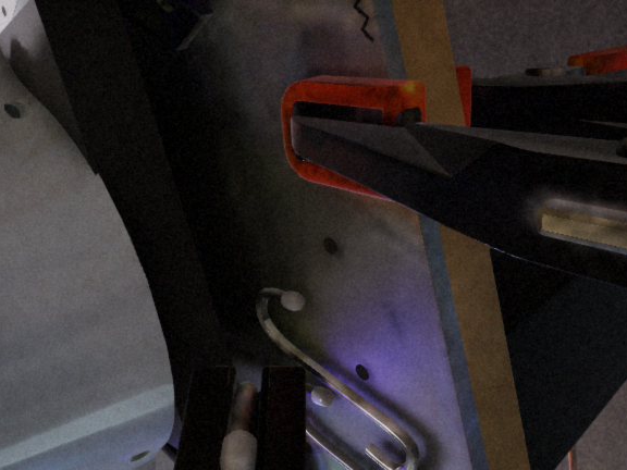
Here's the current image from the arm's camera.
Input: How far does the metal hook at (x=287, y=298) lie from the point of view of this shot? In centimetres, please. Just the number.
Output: 17.7
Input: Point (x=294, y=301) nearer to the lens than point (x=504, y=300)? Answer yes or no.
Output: yes
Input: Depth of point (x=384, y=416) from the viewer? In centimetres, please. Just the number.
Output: 16.6
